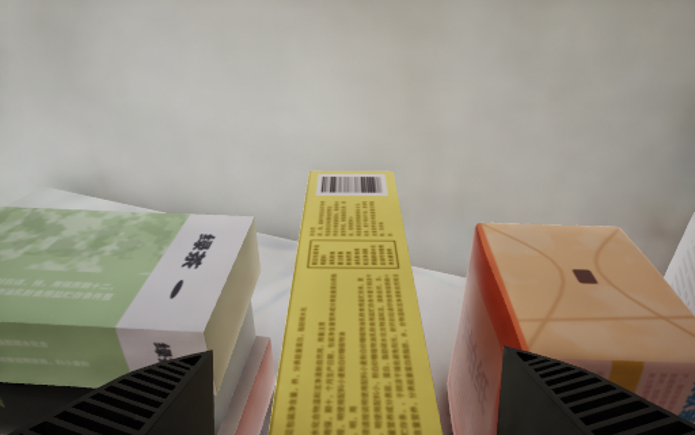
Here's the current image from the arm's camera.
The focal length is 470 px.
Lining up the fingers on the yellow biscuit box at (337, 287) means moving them 6 millimeters to the left and 14 millimeters up.
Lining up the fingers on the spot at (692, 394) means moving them 104 millimeters to the right and 14 millimeters down.
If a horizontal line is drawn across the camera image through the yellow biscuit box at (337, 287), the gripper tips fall below it.
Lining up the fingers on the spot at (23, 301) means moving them 115 millimeters to the left and 8 millimeters up.
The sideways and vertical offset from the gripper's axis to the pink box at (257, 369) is 46 millimeters to the left and 44 millimeters down.
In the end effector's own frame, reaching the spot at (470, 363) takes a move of 49 millimeters to the right, 29 millimeters down and 69 millimeters forward.
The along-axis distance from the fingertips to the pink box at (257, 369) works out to 96 millimeters.
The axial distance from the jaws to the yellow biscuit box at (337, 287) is 36 millimeters.
